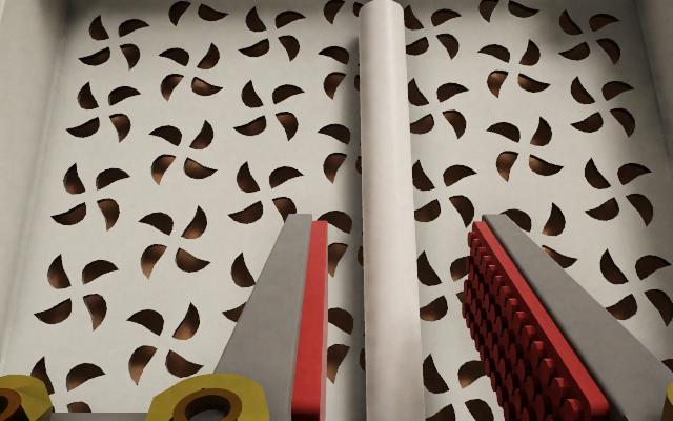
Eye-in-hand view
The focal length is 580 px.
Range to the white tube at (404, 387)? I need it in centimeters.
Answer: 11.8 centimeters.
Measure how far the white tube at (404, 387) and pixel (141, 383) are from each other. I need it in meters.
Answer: 0.059 meters.
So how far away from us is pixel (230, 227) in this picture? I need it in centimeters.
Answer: 14.3 centimeters.
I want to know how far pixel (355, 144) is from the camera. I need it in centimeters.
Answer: 15.1 centimeters.
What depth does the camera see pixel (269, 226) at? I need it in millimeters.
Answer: 143 millimeters.
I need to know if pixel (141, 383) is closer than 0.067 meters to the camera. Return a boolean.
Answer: False
